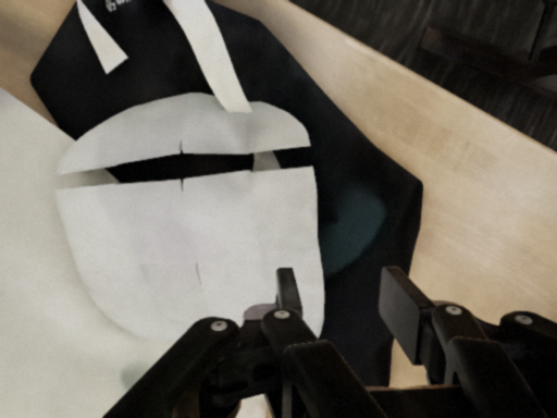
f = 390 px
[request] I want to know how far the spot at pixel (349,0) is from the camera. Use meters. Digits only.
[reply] 1.255
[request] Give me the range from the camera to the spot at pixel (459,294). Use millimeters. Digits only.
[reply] 364
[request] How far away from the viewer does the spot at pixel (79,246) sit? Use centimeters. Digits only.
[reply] 30.1
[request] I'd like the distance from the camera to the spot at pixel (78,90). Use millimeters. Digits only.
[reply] 335
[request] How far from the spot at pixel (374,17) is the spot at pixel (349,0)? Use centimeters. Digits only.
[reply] 9.7
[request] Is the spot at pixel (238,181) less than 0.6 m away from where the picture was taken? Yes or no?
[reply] Yes.
